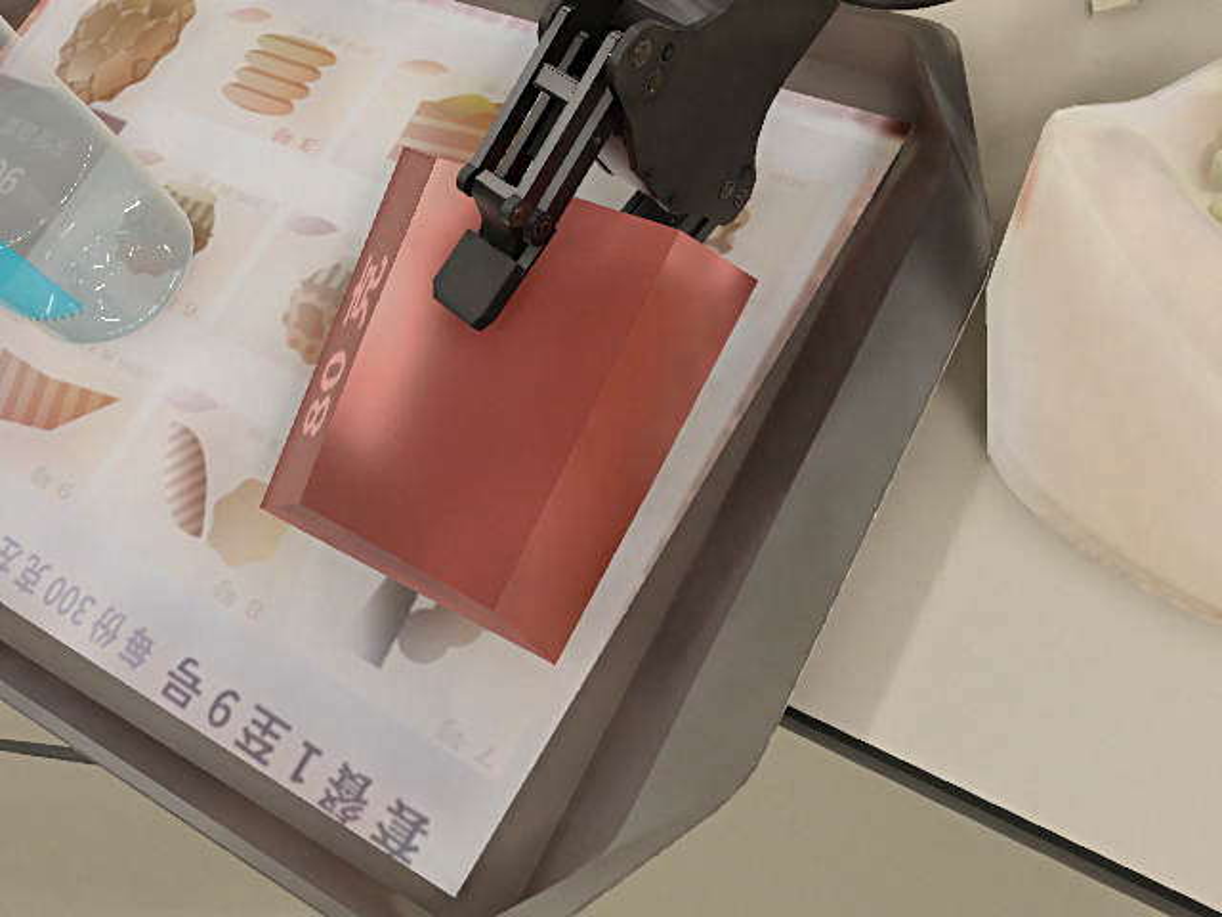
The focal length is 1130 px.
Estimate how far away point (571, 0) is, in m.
0.255
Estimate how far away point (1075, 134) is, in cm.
25.6
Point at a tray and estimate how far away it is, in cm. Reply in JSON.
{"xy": [632, 755], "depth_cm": 27.8}
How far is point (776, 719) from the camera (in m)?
0.264
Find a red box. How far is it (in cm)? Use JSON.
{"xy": [583, 407], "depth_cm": 26.1}
